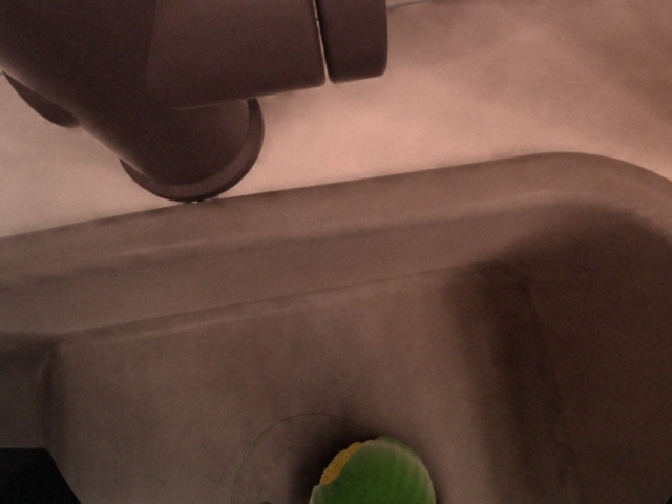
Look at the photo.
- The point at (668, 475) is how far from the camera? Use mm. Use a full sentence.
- Along the camera's viewing axis, the point at (668, 475) is 112 mm out.
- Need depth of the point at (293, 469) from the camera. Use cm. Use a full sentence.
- The point at (293, 469) is at a depth of 15.9 cm.
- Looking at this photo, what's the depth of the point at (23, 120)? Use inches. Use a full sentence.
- Relative to the camera, the point at (23, 120) sits at a depth of 4.9 in.
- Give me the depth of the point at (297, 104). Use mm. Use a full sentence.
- Measured from the camera, the point at (297, 104) is 118 mm away.
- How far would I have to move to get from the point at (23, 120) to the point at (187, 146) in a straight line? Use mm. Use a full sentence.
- As the crow flies, the point at (23, 120) to the point at (187, 146) is 61 mm.
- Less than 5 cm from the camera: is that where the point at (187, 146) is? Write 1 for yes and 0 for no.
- 0
